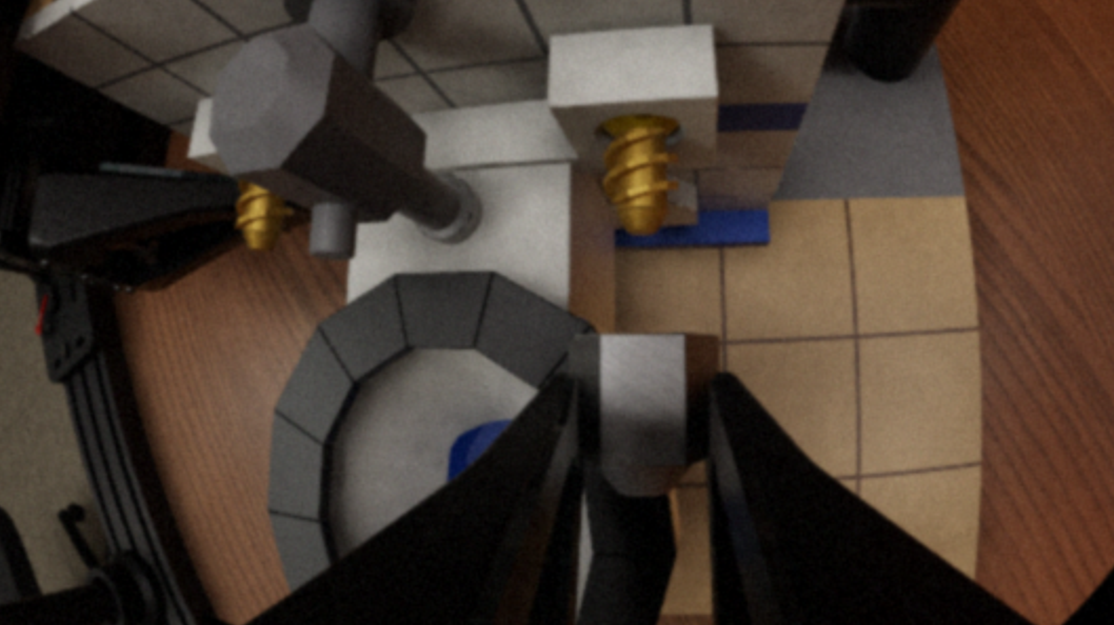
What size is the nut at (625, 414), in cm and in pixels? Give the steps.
Real size ≈ 2.1 cm
Edges: (577, 414), (709, 414)
Apparent size = 709 − 577 = 132 px
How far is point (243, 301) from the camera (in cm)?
28.9
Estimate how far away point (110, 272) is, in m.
0.129
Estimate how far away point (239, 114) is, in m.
0.061
